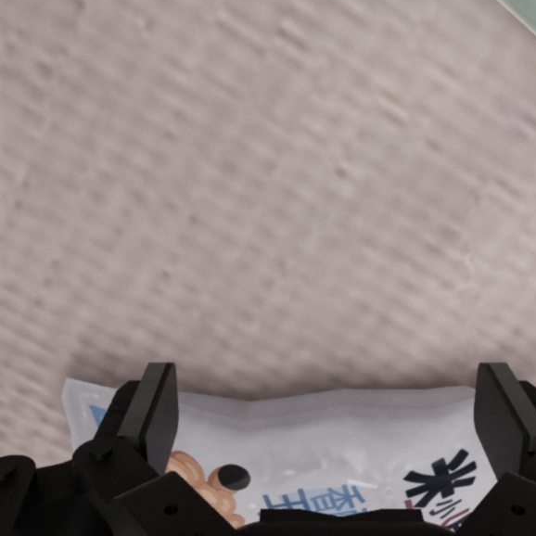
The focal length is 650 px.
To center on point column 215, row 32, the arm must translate left.
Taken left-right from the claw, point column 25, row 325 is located eleven centimetres to the left.
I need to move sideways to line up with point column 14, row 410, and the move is twelve centimetres to the left.
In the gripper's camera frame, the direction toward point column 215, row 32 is up.
